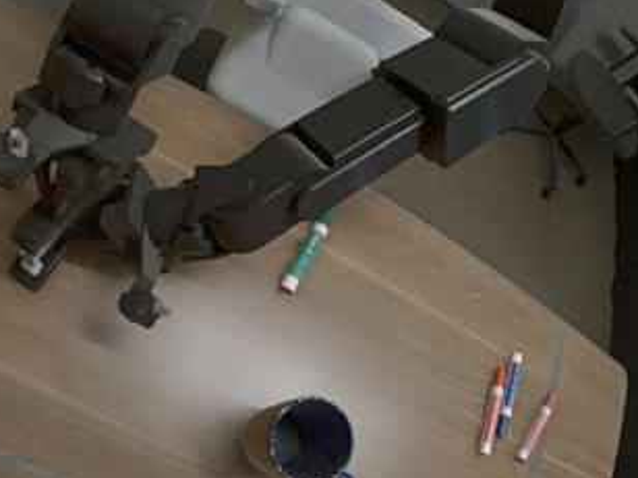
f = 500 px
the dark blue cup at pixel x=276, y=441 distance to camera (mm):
485
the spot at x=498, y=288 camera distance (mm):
701
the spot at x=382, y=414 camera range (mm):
554
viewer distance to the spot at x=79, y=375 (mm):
430
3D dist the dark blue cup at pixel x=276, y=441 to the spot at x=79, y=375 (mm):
210
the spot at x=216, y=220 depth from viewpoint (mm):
410
